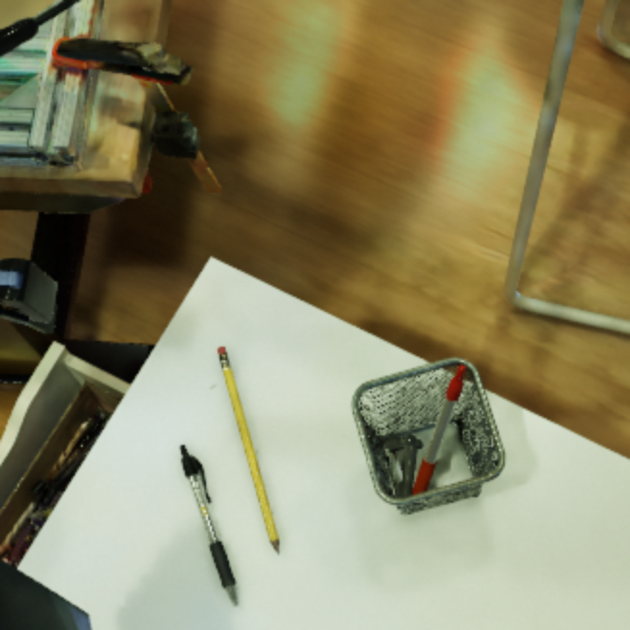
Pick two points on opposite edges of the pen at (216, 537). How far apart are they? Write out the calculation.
Physical size ~ 13.6 cm
Edge pixels: (181, 441), (236, 592)
Size in the image = sqrt((236 - 181)**2 + (592 - 441)**2) = 161 px
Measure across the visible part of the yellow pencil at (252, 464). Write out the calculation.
Physical size ~ 18.8 cm
Edge pixels: (219, 346), (278, 554)
Size in the image = sqrt((278 - 219)**2 + (554 - 346)**2) = 216 px
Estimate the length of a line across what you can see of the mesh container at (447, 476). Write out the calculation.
Physical size ~ 9.8 cm
Edge pixels: (364, 454), (492, 417)
Size in the image = sqrt((492 - 364)**2 + (454 - 417)**2) = 133 px
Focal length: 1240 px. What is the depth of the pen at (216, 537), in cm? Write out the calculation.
Distance from the camera = focal length * physical size / size in the image = 1240 * 13.6 / 161 = 104.7 cm
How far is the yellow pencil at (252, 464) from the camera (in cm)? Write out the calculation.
Distance from the camera = focal length * physical size / size in the image = 1240 * 18.8 / 216 = 107.9 cm
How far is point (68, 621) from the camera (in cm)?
82.8
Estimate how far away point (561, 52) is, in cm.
125.9
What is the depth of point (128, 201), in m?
1.977
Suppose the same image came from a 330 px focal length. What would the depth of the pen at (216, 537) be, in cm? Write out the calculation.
Distance from the camera = focal length * physical size / size in the image = 330 * 13.6 / 161 = 27.9 cm
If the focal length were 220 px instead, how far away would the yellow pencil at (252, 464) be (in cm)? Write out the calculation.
Distance from the camera = focal length * physical size / size in the image = 220 * 18.8 / 216 = 19.1 cm
